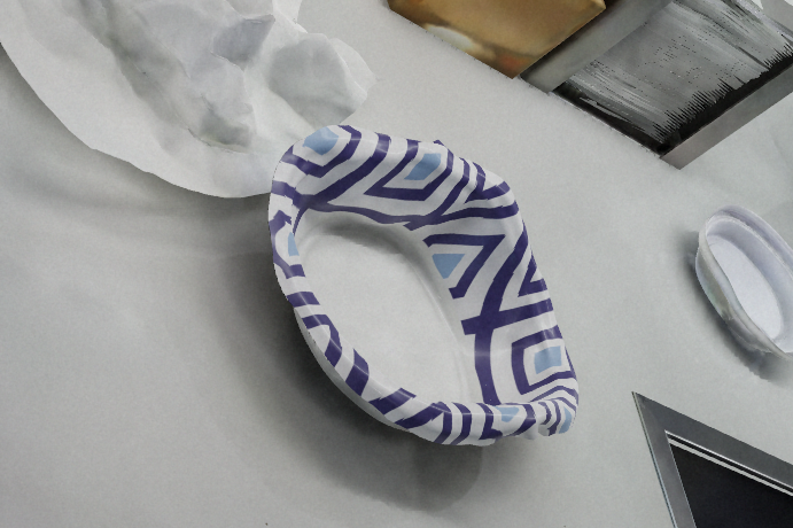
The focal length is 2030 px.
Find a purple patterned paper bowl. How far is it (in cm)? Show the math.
Location: (383, 225)
Edge pixels: (360, 128), (465, 444)
Size in the image = sqrt((465 - 360)^2 + (444 - 128)^2) = 333 px
Real size ≈ 12.3 cm
Depth = focal length * real size / size in the image = 2030 * 12.3 / 333 = 75.0 cm
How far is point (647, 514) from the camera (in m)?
0.861
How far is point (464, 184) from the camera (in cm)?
78.2
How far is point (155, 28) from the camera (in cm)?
72.4
